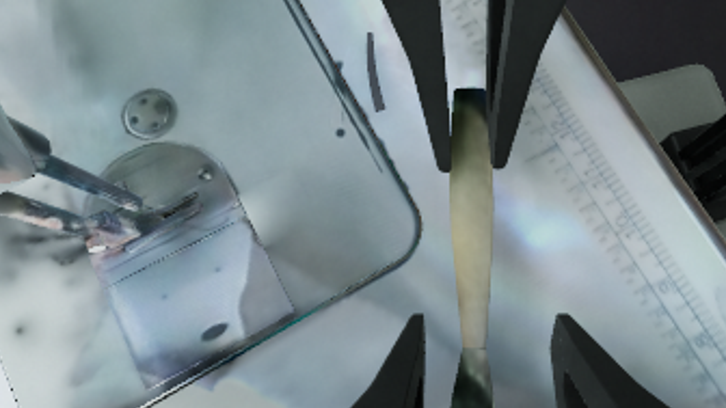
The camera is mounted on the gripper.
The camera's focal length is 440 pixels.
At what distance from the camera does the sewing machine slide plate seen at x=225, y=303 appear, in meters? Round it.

0.19 meters

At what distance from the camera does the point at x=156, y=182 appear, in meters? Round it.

0.21 meters

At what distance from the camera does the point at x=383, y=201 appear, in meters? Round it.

0.19 meters

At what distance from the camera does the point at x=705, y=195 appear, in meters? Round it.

0.57 meters

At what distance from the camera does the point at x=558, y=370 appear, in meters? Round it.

0.10 meters

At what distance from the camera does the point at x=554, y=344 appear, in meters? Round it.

0.11 meters

